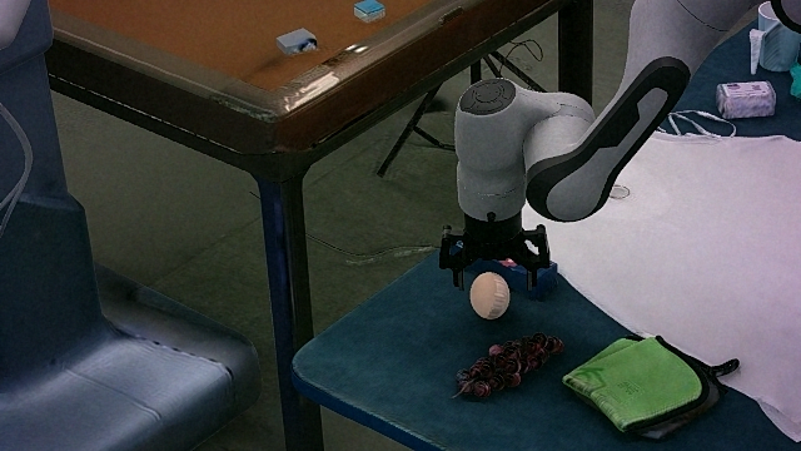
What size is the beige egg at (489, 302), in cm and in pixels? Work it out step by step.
Real span ≈ 6.4 cm
Opposite edges: (489, 272), (489, 319)
Span in pixels = 319 − 272 = 47 px
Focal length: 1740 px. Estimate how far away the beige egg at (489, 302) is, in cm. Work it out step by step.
Distance = focal length × real span / span in pixels = 1740 × 6.4 / 47 = 236.9 cm
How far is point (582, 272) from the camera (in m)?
2.465
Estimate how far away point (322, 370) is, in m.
2.309
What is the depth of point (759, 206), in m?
2.592
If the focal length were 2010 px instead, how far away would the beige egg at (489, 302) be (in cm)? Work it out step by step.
Distance = focal length × real span / span in pixels = 2010 × 6.4 / 47 = 273.7 cm
